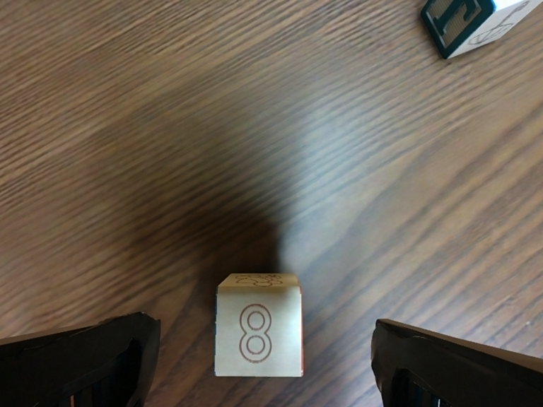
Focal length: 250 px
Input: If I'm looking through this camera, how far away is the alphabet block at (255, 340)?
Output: It's 8.4 centimetres away.
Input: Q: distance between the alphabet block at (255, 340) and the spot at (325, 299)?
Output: Estimated: 4.3 centimetres.
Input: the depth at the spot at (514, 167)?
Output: It's about 11.9 centimetres away.
